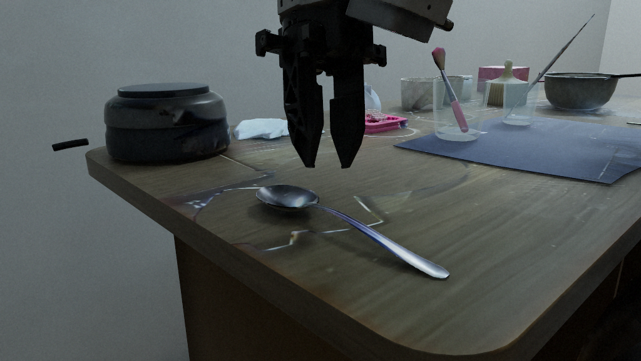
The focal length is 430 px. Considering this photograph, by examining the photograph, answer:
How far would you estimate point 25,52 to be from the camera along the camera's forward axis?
2.420 ft

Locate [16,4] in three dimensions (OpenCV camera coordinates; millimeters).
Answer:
(-500, -290, 716)

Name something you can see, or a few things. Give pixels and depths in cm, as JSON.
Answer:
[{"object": "pink handled brush", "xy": [437, 59], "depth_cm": 58.2}, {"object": "small electric hot plate", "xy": [175, 114], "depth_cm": 47.5}, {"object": "silver spoon", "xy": [265, 195], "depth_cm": 36.3}, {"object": "white crumpled tissue", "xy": [276, 126], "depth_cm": 63.7}, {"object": "metal pot", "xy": [577, 93], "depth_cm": 77.6}, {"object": "clear cup", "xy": [464, 98], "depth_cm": 53.9}]

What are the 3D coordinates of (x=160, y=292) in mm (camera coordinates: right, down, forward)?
(-372, 260, 1010)

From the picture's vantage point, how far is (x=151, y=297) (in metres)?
0.998

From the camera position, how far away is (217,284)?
580mm

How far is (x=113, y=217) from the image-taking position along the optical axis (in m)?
0.899

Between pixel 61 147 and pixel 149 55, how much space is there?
15.87 inches

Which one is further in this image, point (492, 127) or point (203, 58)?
point (203, 58)

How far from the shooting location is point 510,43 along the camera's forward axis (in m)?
1.903

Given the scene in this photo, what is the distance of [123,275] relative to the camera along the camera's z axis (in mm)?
941

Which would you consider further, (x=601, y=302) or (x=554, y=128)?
(x=601, y=302)

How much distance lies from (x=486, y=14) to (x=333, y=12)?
65.93 inches

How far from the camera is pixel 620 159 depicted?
0.475 metres

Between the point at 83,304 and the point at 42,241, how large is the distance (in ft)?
0.542

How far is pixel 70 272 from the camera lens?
86.5cm

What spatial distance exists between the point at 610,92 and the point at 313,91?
726 millimetres

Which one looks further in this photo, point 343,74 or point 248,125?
point 248,125
